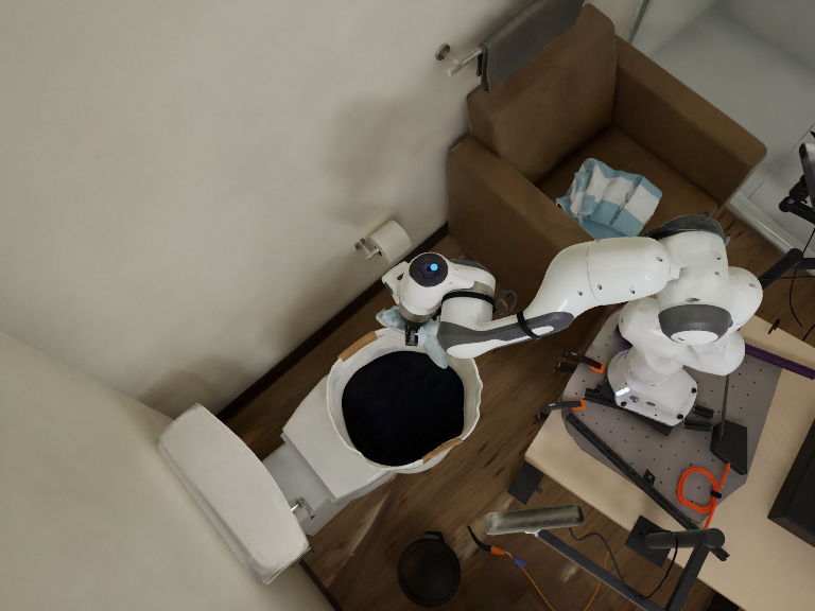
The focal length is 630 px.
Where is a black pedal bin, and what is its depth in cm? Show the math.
Location: (423, 578)
Edges: (410, 544), (447, 600)
Size in pixels = sqrt((447 - 410)^2 + (600 - 544)^2) = 67 px
Physical size ≈ 20.3 cm
Distance from the camera = focal length * physical size / size in pixels = 630 * 20.3 / 67 = 190.9 cm
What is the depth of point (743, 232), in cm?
268.8
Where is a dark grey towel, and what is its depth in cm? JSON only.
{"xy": [514, 38], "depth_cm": 176.7}
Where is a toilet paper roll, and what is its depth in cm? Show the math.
Location: (392, 234)
Edges: (379, 229), (400, 254)
Size in pixels = sqrt((400 - 379)^2 + (254 - 229)^2) = 33 px
Physical size ≈ 11.2 cm
Distance from the camera = focal length * physical size / size in pixels = 630 * 11.2 / 33 = 213.8 cm
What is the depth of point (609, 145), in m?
2.362
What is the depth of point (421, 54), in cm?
167.0
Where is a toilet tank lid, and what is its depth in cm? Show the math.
Location: (279, 535)
Edges: (183, 413), (291, 562)
Size in pixels = sqrt((291 - 183)^2 + (562 - 413)^2) = 184 px
Physical size ≈ 48.6 cm
Distance from the camera = focal length * physical size / size in pixels = 630 * 48.6 / 184 = 166.4 cm
